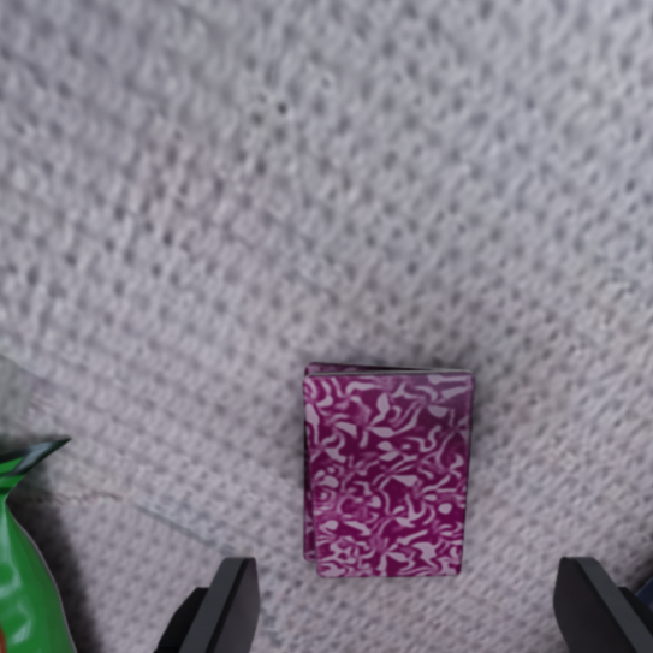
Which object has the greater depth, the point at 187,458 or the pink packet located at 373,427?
point at 187,458
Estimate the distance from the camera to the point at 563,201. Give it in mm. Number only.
80
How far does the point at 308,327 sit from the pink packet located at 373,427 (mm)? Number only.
41
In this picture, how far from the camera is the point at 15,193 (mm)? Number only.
107
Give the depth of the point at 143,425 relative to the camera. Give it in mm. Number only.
126
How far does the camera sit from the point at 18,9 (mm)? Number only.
92
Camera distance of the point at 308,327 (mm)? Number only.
105
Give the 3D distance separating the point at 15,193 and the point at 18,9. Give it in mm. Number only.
48
